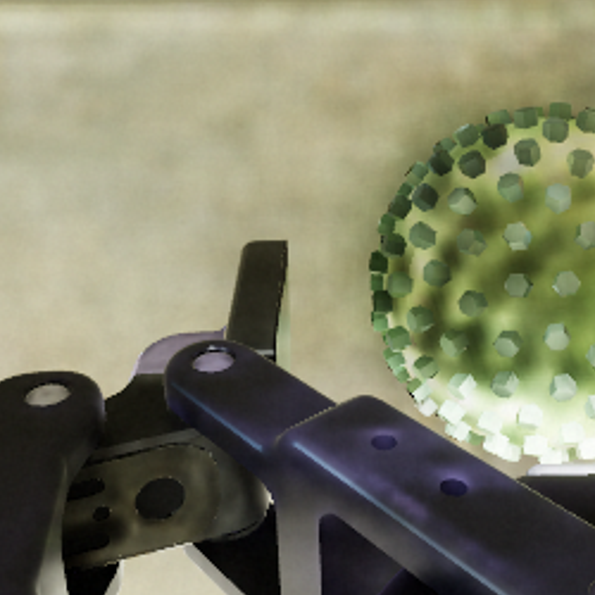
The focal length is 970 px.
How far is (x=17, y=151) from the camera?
0.192 meters

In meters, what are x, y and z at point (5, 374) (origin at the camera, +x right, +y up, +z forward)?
(-0.059, -0.015, 0.202)

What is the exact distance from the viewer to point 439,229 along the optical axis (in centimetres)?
16.0

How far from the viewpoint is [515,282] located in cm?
15.3

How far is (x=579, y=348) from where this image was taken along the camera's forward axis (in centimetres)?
15.6

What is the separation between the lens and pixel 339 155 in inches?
7.43

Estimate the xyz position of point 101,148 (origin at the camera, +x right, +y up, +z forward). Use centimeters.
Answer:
(-3.9, 3.0, 19.1)

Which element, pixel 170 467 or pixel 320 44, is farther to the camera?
pixel 320 44

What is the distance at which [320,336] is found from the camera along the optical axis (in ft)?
0.646

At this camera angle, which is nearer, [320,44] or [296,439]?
[296,439]

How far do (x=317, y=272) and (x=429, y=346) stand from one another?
0.123 feet

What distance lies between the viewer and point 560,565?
0.077 metres

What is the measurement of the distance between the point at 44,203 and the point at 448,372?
0.088 m

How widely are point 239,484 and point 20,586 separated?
38 millimetres

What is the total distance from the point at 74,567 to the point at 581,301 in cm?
8.6

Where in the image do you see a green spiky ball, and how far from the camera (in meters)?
[579, 348], 0.156 meters

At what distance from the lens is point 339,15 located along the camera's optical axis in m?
0.182

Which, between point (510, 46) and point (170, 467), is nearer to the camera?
point (170, 467)
